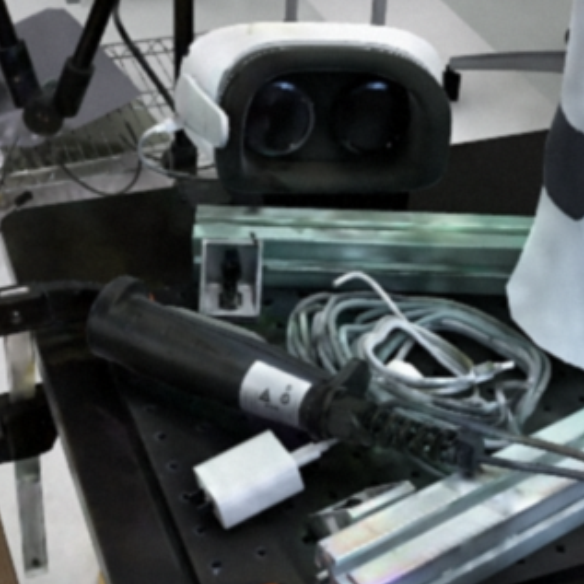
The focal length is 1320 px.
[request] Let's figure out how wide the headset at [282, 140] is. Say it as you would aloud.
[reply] twelve centimetres
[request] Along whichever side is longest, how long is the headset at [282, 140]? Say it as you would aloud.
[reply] eighteen centimetres
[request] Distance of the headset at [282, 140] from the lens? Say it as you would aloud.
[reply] eighty-nine centimetres
